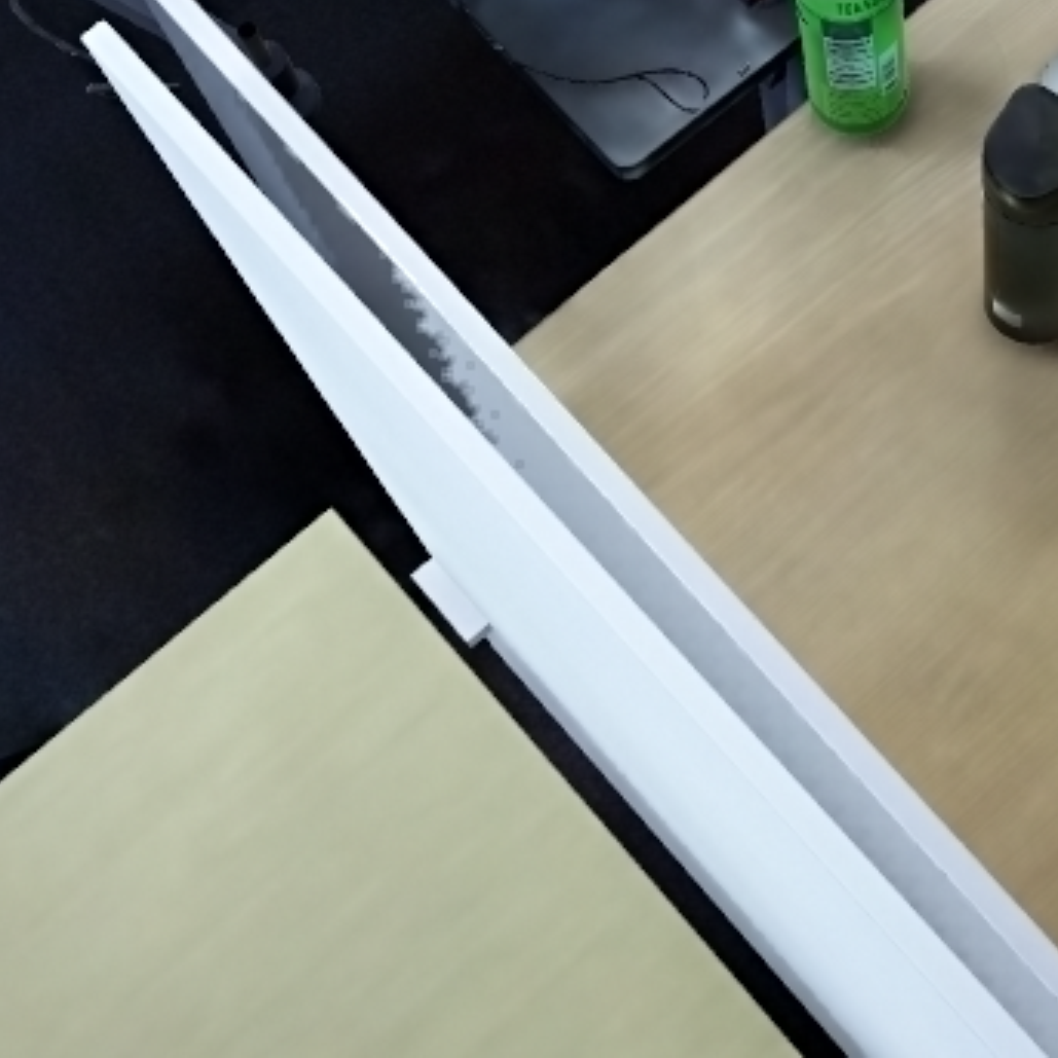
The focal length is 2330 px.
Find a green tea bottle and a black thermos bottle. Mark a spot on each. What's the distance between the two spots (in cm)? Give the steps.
Green tea bottle: at (862, 66), depth ≈ 145.7 cm
Black thermos bottle: at (1019, 276), depth ≈ 137.3 cm
Offset across the image ≈ 15.8 cm
Depth offset = 145.7 − 137.3 = 8.4 cm
Total distance = √(offset across the image² + depth offset²) = √(15.8² + 8.4²) = 17.9 cm
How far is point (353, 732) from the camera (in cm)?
141.8
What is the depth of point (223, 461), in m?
2.337
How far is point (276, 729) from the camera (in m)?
1.425
